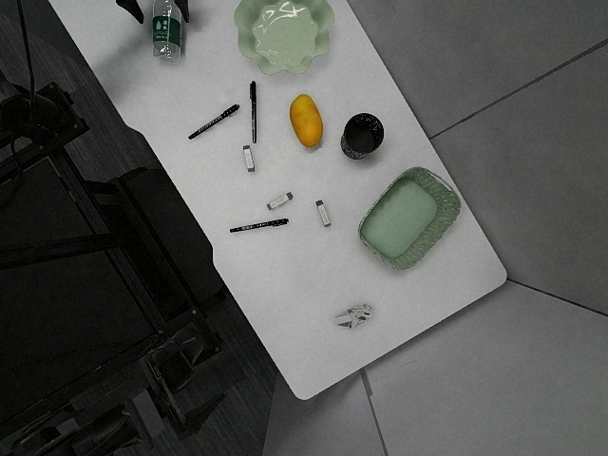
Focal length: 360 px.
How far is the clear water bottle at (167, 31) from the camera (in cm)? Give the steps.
True size ≈ 6.2 cm
Opposite edges: (152, 31), (181, 31)
Apparent size = 181 - 152 = 29 px
Distance = focal length * true size / apparent size = 360 * 6.2 / 29 = 77.0 cm
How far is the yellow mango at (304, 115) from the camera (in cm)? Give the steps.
True size ≈ 11.8 cm
Opposite edges: (296, 96), (316, 145)
Apparent size = sqrt((316 - 296)^2 + (145 - 96)^2) = 53 px
Distance = focal length * true size / apparent size = 360 * 11.8 / 53 = 80.2 cm
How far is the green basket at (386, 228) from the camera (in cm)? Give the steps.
True size ≈ 17.1 cm
Opposite edges: (382, 193), (437, 241)
Apparent size = sqrt((437 - 382)^2 + (241 - 193)^2) = 73 px
Distance = focal length * true size / apparent size = 360 * 17.1 / 73 = 84.3 cm
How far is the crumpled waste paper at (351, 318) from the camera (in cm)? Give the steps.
True size ≈ 8.7 cm
Opposite edges: (338, 325), (371, 308)
Apparent size = sqrt((371 - 338)^2 + (325 - 308)^2) = 37 px
Distance = focal length * true size / apparent size = 360 * 8.7 / 37 = 84.6 cm
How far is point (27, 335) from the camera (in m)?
0.884
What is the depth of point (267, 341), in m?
0.869
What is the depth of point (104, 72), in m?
0.843
